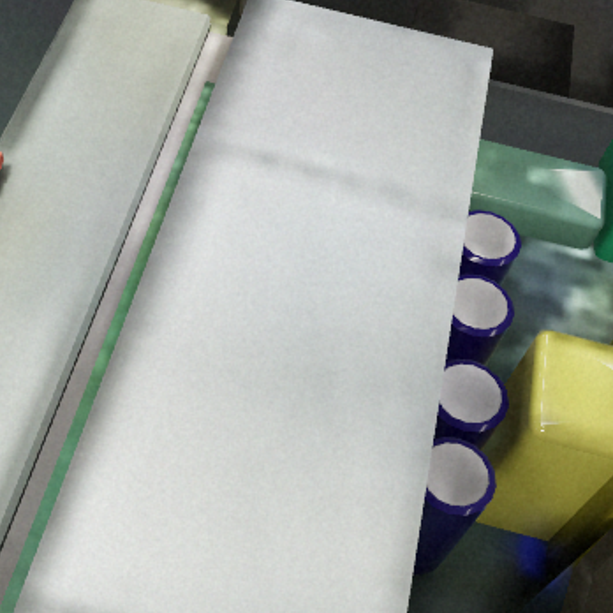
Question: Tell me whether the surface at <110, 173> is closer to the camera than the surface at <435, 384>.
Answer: No

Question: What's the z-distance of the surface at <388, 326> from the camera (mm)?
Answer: 173 mm

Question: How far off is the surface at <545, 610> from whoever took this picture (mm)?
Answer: 181 mm

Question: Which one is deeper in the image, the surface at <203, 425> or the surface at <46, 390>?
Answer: The surface at <46, 390>

